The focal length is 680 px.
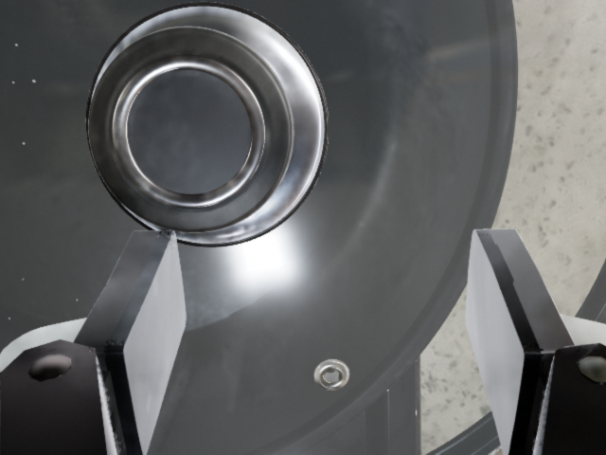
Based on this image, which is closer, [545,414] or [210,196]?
[545,414]

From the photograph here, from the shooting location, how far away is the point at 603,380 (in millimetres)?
81

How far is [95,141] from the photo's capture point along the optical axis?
0.500 ft

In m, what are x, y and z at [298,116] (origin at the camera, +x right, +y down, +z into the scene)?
(-0.001, -0.028, 0.170)

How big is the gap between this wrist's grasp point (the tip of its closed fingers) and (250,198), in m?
0.029

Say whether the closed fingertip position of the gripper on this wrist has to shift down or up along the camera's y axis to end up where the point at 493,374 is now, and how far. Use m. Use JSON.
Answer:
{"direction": "down", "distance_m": 0.018}

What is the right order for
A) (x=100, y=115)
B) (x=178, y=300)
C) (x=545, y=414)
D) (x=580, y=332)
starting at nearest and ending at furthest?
(x=545, y=414) → (x=580, y=332) → (x=178, y=300) → (x=100, y=115)

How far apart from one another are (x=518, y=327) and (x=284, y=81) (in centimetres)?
9.6

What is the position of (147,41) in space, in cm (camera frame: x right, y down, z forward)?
(-3.3, -4.0, 14.8)

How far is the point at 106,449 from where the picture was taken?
0.073 m

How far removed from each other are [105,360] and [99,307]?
0.011m

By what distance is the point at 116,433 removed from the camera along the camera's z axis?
3.82 inches

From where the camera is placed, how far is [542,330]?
94 mm

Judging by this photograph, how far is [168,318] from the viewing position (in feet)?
0.393

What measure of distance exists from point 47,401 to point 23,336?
24mm

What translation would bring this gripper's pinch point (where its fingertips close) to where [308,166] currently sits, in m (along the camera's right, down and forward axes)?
(-0.003, -0.021, 0.041)

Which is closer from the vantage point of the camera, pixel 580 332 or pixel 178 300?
pixel 580 332

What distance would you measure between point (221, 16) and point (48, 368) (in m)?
0.108

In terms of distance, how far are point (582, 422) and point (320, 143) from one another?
11.0 centimetres

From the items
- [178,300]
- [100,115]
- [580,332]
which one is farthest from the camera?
[100,115]

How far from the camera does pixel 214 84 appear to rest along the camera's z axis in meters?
0.149

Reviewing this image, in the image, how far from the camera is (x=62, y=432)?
75 mm

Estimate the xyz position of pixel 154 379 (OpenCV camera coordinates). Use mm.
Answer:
(-24, 24, 110)

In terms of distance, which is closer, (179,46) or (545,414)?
(545,414)

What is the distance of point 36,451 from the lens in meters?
0.073

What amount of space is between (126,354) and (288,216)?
8.8cm

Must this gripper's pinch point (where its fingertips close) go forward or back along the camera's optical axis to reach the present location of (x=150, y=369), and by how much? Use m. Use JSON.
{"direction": "back", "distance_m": 0.025}
